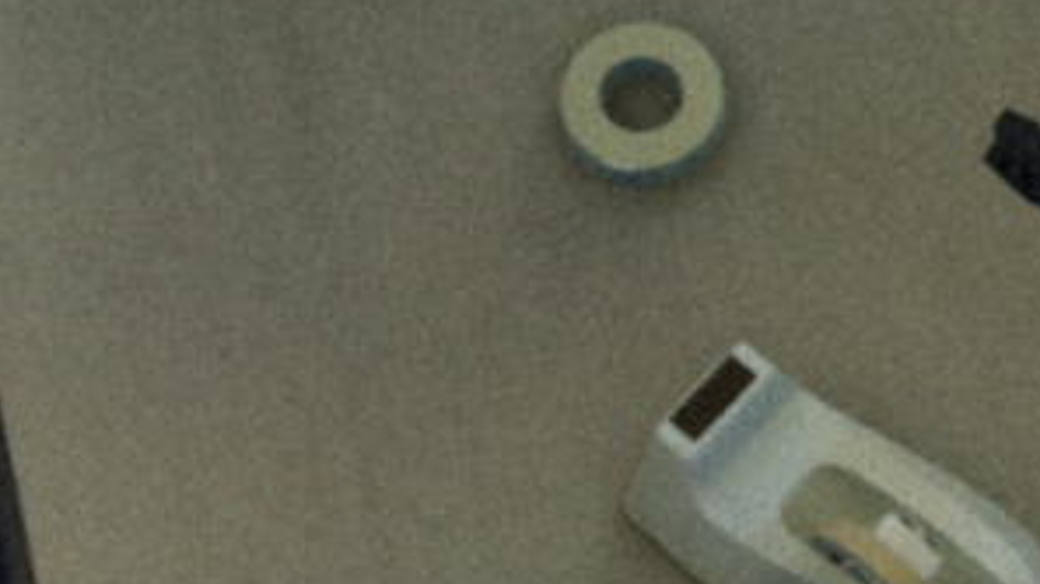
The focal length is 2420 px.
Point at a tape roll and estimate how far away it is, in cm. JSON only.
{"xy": [663, 145], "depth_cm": 68.0}
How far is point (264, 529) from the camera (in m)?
0.658
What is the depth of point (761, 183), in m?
0.689
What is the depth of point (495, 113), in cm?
70.0
